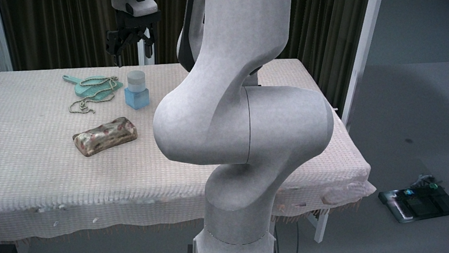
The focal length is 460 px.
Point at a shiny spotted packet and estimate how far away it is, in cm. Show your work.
Position in the image: (120, 131)
Opposite edges: (76, 147), (134, 125)
Size in the image = sqrt((134 - 76)^2 + (147 - 125)^2) = 62 px
Actual size ≈ 15.3 cm
Depth = focal length * actual size / size in the image = 460 * 15.3 / 62 = 113.5 cm
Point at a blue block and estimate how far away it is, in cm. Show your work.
Position in the image: (131, 97)
Opposite edges: (125, 99), (149, 97)
Size in the image = sqrt((149 - 125)^2 + (99 - 97)^2) = 24 px
Actual size ≈ 7.0 cm
Depth = focal length * actual size / size in the image = 460 * 7.0 / 24 = 134.2 cm
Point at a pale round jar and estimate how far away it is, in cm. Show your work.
Position in the image: (141, 87)
Opposite edges: (128, 87), (145, 86)
Size in the image = sqrt((145 - 128)^2 + (87 - 86)^2) = 17 px
Actual size ≈ 5.0 cm
Depth = focal length * actual size / size in the image = 460 * 5.0 / 17 = 135.3 cm
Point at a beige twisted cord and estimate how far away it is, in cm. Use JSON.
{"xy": [110, 78], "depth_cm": 139.3}
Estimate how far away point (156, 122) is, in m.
0.62
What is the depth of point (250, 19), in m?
0.55
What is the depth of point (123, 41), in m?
1.19
